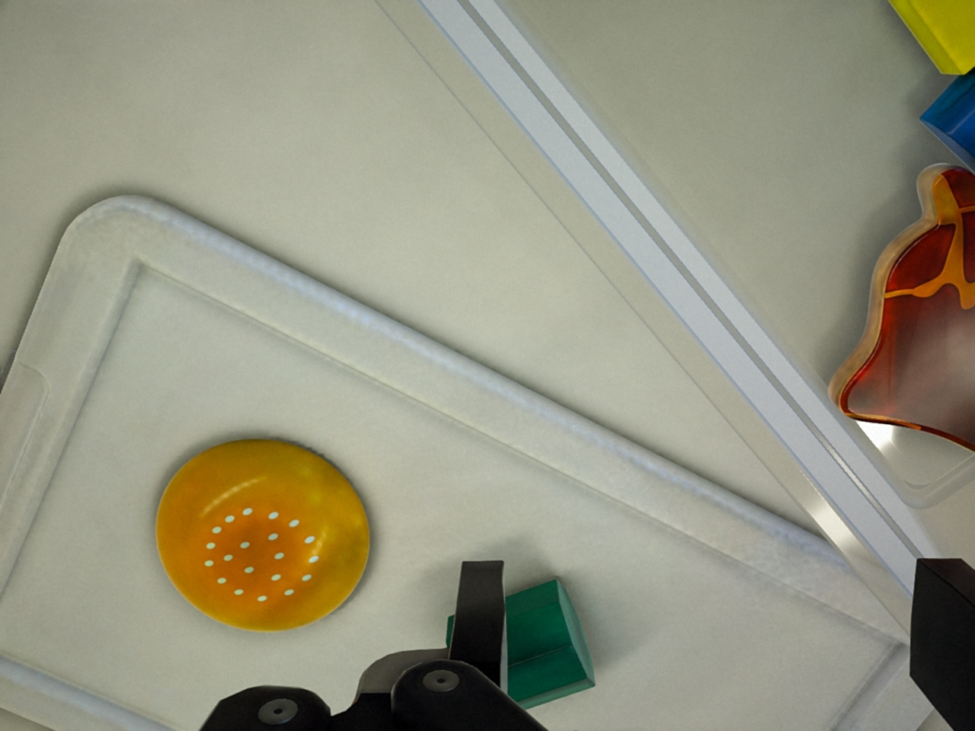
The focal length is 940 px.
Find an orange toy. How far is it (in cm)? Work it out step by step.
Pixel: (295, 528)
Edge pixels: (155, 535), (369, 535)
Size in pixels = 369 - 155 = 214 px
Real size: about 7.0 cm
Depth = focal length * real size / size in pixels = 940 * 7.0 / 214 = 30.7 cm
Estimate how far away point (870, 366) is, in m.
0.291
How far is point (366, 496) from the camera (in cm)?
31.8
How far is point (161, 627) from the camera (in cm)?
33.5
